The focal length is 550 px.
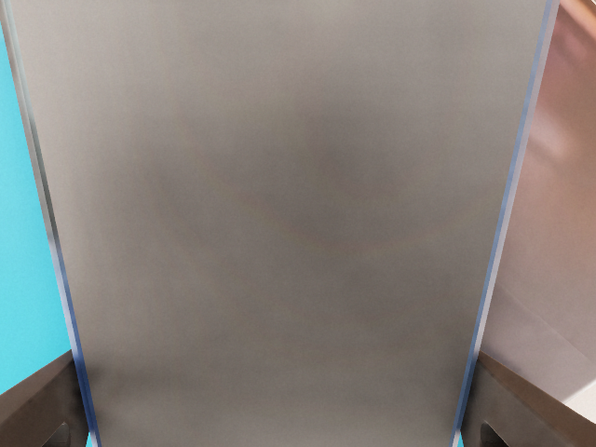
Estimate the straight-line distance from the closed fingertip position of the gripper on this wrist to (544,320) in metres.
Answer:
0.075

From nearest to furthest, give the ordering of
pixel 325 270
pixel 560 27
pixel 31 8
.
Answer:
pixel 31 8 → pixel 325 270 → pixel 560 27

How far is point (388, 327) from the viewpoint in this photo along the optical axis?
99 millimetres

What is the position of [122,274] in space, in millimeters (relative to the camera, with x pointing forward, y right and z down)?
(91, -29, 8)

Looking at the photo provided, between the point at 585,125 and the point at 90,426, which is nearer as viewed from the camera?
the point at 90,426

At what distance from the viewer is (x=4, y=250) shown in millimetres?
122

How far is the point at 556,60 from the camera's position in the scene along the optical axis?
13.6cm

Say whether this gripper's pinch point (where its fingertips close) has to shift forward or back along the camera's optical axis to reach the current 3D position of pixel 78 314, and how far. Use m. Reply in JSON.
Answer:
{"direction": "back", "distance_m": 0.021}

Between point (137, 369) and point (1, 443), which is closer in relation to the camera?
point (1, 443)

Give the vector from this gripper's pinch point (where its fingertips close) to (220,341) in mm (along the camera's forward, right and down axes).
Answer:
(-17, -9, -10)

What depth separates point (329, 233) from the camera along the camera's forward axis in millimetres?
89

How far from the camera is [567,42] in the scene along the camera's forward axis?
13.6cm

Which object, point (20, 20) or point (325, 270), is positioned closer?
point (20, 20)

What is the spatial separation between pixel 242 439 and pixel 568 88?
4.44 inches

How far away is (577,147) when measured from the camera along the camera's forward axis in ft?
0.464

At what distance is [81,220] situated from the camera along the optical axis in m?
0.086

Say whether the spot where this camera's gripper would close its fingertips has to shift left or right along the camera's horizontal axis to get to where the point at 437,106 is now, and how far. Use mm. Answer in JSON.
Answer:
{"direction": "right", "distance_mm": 25}

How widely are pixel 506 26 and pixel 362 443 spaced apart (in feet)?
0.269

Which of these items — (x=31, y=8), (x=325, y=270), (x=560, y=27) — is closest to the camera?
(x=31, y=8)

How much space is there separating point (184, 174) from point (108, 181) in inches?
0.46

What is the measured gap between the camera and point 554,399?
0.291ft

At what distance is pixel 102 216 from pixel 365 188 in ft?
0.136

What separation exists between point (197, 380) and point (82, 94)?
0.182ft

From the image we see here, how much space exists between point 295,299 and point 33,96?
5.2 centimetres

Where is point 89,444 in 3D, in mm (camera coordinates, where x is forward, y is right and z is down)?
(152, -58, 62)

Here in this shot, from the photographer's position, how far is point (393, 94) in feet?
0.259

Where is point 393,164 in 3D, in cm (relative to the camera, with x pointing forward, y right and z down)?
(8.4, 1.4, -0.9)
